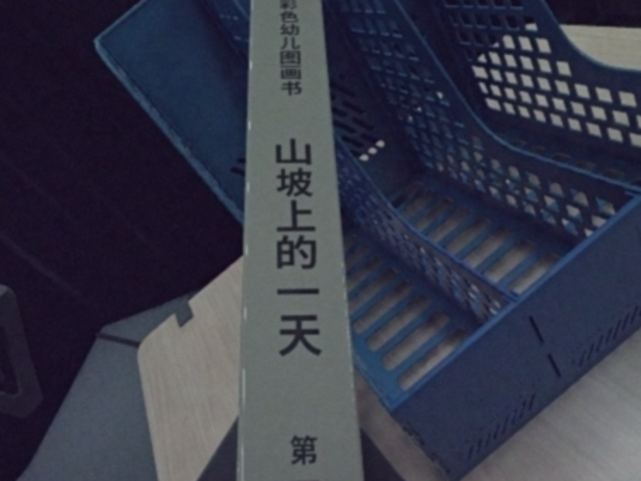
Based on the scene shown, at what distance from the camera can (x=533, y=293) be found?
0.856ft

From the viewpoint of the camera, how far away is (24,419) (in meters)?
1.677

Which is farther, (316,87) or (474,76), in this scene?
(474,76)

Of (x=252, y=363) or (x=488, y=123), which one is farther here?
(x=488, y=123)

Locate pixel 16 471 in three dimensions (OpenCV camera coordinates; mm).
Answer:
(-1015, 771, 1627)

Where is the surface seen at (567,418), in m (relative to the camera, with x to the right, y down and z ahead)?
(0.138, 0.101, 0.301)

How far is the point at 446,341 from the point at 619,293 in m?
0.120

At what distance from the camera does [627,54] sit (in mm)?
490

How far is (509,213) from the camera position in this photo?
0.415m

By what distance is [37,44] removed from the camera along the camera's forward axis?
127.6cm

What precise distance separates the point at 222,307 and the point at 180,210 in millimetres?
1141

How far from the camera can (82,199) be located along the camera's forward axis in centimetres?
160.4

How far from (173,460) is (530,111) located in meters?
0.428

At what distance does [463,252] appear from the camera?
1.370ft

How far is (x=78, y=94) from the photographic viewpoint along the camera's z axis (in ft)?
4.495

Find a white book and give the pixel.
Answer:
(301, 239)

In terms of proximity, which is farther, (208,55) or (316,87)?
(208,55)

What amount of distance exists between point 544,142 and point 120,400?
159.1cm
